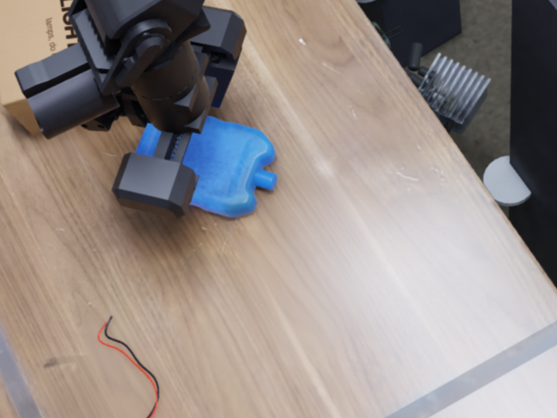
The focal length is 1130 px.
Question: Q: distance between the surface at column 60, row 234 and the surface at column 547, row 238?
Options: 83.0 cm | 159.1 cm
Answer: 83.0 cm

Question: The surface at column 82, row 371 and the surface at column 547, row 238: which one is nearer to the camera?
Options: the surface at column 82, row 371 | the surface at column 547, row 238
Answer: the surface at column 82, row 371

Question: i need the depth for the surface at column 150, row 239
Options: 50.3 cm | 73.4 cm | 107.1 cm | 156.1 cm
Answer: 107.1 cm

Question: Give me the depth of the surface at column 288, row 86.
Options: 109.7 cm | 401.6 cm | 209.9 cm | 57.4 cm
Answer: 109.7 cm

Question: is the camera less than 60 cm away from the surface at column 329, row 268
Options: No | Yes
Answer: No

Question: Give an estimate of the distance between the surface at column 329, row 268 and the surface at column 288, row 86.
Options: 36.7 cm | 19.1 cm | 70.5 cm
Answer: 19.1 cm

Question: Depth of the surface at column 423, row 48 minus depth of the surface at column 60, row 234?
Options: 170.6 cm | 315.0 cm | 92.4 cm
Answer: 92.4 cm

